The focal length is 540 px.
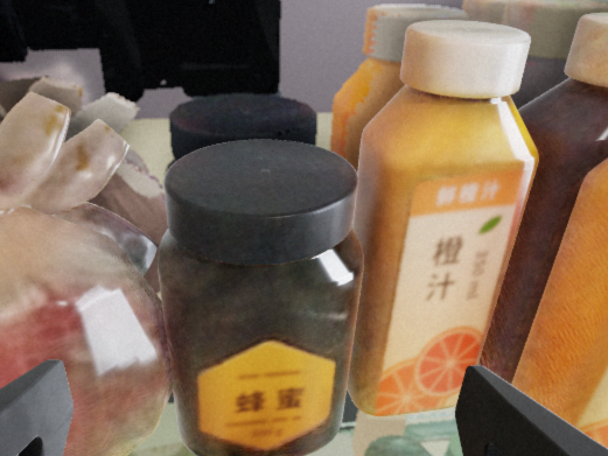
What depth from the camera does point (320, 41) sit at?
204 millimetres

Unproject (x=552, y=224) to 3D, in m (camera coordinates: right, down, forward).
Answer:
(0.092, -0.001, 0.207)

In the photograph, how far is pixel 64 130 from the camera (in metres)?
0.182

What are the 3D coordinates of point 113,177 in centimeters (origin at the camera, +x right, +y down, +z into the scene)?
(-7.7, -2.0, 21.3)

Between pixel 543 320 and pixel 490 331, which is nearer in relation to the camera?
pixel 543 320

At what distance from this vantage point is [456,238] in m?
0.201

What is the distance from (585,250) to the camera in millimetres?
187

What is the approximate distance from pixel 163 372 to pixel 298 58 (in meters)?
0.127

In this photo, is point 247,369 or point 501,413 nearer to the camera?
point 501,413

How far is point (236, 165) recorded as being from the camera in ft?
0.628

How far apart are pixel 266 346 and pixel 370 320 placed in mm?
53

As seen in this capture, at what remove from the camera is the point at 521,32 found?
188 millimetres

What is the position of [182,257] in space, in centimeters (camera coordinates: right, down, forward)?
(-4.1, 1.0, 17.8)

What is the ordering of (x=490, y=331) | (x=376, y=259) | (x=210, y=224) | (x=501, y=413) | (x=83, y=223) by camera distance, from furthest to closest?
(x=490, y=331) > (x=376, y=259) > (x=83, y=223) > (x=210, y=224) > (x=501, y=413)

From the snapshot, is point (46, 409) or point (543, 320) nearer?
point (46, 409)

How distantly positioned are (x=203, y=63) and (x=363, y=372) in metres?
0.142

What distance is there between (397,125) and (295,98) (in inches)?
1.71

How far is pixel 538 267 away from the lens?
21.6 centimetres

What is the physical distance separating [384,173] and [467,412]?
0.102m

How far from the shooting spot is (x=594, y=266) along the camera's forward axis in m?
0.183

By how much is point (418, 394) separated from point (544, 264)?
77 millimetres

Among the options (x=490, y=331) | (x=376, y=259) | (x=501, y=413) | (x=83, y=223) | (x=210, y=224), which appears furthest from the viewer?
(x=490, y=331)

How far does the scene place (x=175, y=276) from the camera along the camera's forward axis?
0.580ft
